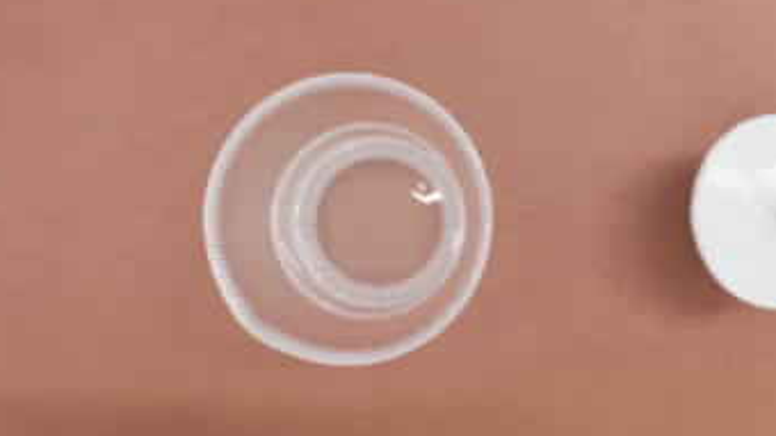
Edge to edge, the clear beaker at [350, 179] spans 5.9 cm.
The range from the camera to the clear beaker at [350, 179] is 18.5 cm.
